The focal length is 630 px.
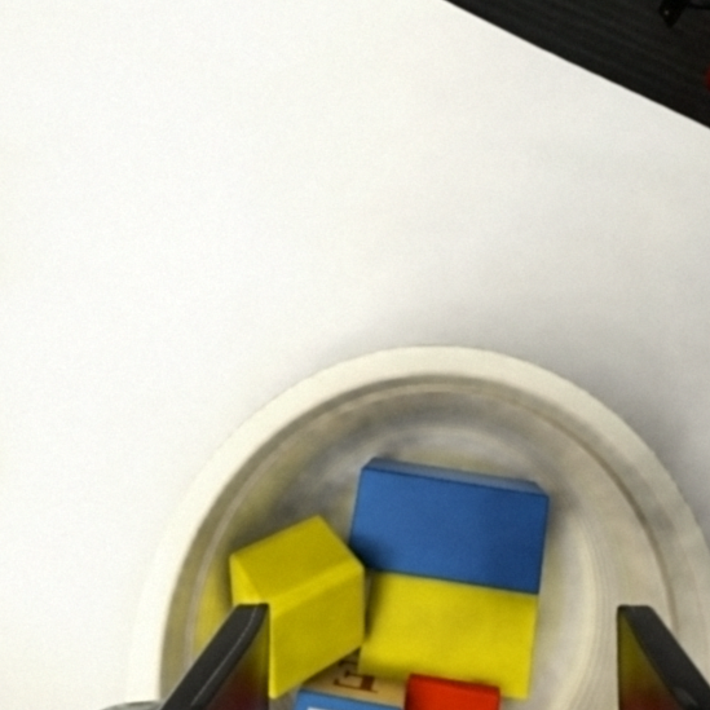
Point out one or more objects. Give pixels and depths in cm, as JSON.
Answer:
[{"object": "long yellow block", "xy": [485, 616], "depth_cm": 20.1}, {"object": "yellow cube block", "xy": [303, 603], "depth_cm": 18.4}, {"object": "long blue block", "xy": [505, 546], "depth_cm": 19.8}]

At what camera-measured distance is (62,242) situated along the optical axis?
0.867 ft

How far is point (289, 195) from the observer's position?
0.833 ft

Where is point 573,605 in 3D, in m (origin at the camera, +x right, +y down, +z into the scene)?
(0.078, 0.081, 0.225)

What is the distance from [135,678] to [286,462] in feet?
0.200

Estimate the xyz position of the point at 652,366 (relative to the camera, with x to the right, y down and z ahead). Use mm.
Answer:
(117, 2, 231)

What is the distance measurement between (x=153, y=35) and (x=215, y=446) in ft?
0.572

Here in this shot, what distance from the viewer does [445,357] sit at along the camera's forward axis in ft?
0.595

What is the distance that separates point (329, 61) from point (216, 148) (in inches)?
2.36

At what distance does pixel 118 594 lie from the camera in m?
0.253

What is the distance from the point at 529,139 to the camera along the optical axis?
0.794 ft

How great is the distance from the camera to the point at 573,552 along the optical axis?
224 mm

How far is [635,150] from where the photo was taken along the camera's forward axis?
236 mm

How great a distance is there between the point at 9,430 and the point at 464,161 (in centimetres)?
19.8

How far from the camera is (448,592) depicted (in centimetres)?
20.3
